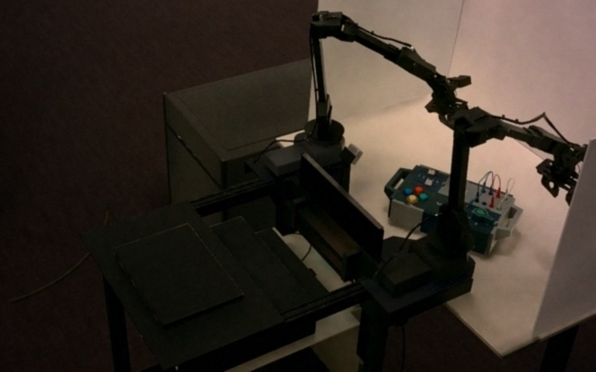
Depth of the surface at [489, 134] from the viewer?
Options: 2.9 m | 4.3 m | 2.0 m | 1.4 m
2.0 m
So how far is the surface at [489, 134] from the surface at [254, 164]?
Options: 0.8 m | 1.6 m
0.8 m
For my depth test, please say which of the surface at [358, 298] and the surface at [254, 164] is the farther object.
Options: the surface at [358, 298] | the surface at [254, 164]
the surface at [254, 164]
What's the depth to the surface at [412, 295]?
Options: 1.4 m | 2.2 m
2.2 m
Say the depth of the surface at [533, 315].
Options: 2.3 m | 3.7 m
2.3 m
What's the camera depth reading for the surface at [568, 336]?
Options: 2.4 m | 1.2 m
2.4 m
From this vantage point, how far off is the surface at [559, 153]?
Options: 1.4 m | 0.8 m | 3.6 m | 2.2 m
2.2 m
